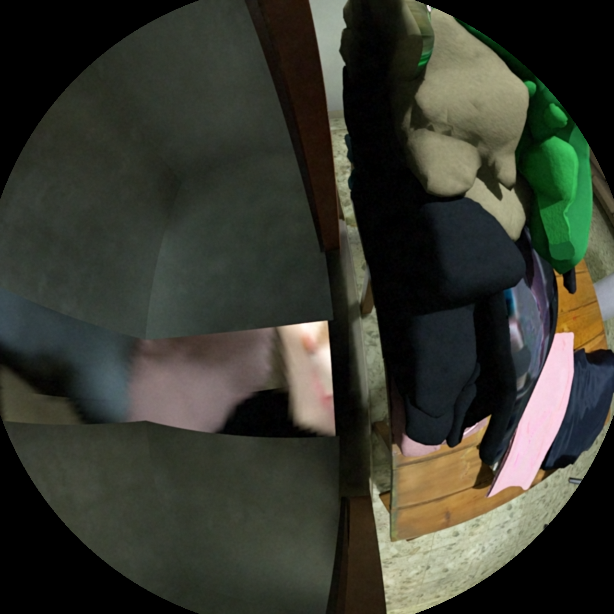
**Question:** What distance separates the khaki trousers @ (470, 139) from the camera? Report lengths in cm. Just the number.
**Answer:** 8

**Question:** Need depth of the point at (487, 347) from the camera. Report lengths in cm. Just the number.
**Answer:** 15

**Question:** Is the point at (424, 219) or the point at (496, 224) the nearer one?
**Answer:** point at (496, 224)

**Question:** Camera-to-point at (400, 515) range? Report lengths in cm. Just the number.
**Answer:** 26

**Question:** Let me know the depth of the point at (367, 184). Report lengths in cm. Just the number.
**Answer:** 29

